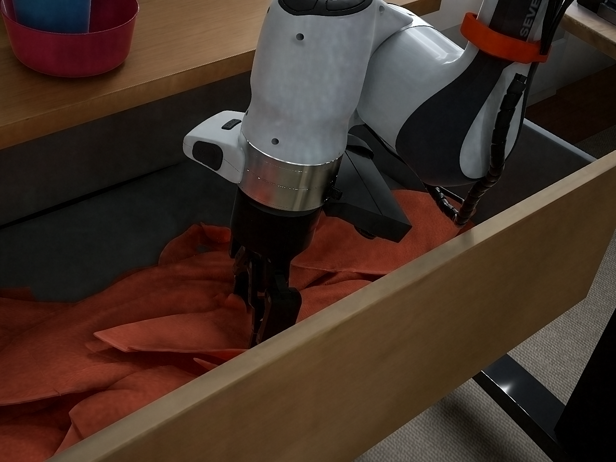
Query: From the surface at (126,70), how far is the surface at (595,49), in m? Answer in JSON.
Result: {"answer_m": 2.038}
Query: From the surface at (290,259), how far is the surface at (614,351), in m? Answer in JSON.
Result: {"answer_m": 0.630}
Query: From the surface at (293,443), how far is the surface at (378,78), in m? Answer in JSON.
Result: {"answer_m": 0.293}
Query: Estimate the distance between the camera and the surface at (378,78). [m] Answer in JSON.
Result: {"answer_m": 0.712}
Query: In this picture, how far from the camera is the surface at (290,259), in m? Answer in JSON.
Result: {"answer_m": 0.785}
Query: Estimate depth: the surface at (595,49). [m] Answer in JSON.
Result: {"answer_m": 2.560}
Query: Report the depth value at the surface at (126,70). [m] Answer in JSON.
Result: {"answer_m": 0.807}
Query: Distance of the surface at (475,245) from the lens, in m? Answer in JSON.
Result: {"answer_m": 0.745}
